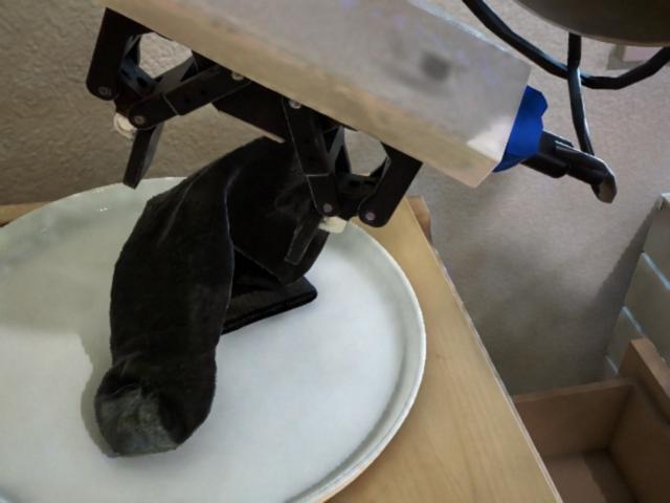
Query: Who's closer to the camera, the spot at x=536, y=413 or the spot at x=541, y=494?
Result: The spot at x=541, y=494.
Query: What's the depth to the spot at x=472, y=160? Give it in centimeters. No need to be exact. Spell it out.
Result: Twenty-six centimetres.
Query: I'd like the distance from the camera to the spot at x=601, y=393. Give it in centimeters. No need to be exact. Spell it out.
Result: Seventy-nine centimetres.
